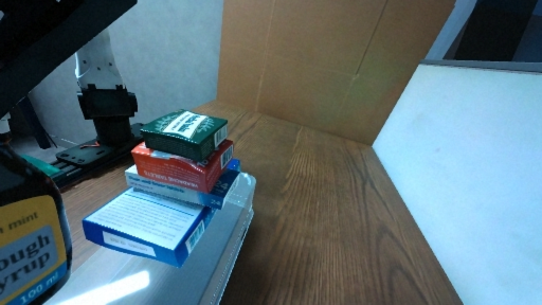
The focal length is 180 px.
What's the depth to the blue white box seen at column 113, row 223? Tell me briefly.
It's 177 mm away.
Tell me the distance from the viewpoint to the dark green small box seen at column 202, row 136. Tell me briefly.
About 179 mm from the camera.
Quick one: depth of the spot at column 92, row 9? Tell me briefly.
The spot at column 92, row 9 sits about 73 mm away.
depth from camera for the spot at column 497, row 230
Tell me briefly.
Approximately 305 mm.
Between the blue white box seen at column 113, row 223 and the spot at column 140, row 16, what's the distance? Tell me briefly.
Roughly 1078 mm in a straight line.
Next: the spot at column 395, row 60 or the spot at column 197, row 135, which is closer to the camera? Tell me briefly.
The spot at column 197, row 135.
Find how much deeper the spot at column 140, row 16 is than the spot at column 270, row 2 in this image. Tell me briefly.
Roughly 153 mm.
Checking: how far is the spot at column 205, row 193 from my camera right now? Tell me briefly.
Roughly 192 mm.
